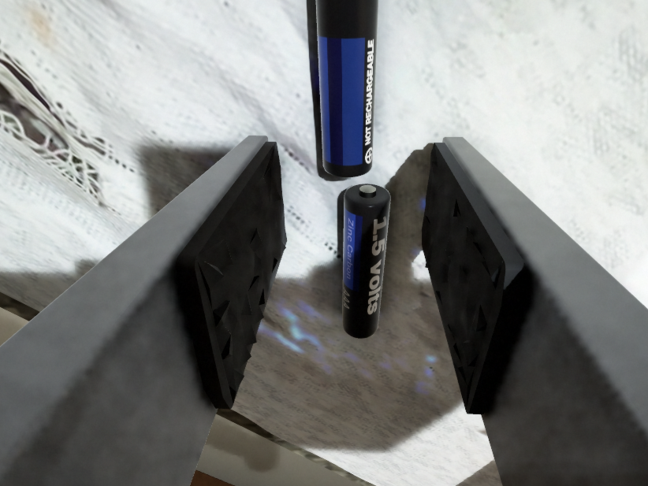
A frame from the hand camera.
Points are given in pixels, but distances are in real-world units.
Q: Report the point-to-point distance between the point at (466, 19) and the point at (325, 384).
A: 11.4 centimeters
Q: How far is the point at (325, 384) from me, looking through this camera?
A: 13.2 centimeters
Q: Determine the distance from the point at (463, 434) to the point at (452, 94).
A: 12.8 centimeters
Q: For this image, determine the depth of the point at (463, 434).
A: 14.3 centimeters
Q: Along the viewing direction, how far away is the point at (452, 94)?
A: 7.4 centimeters
